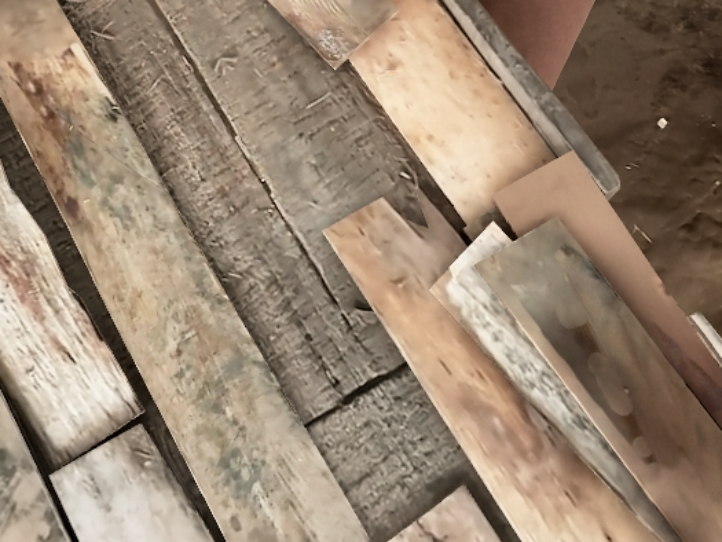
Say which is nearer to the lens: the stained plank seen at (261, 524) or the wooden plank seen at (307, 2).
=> The stained plank.
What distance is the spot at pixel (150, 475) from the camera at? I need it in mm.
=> Roughly 352 millimetres.
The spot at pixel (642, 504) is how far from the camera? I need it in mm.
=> Roughly 306 millimetres.
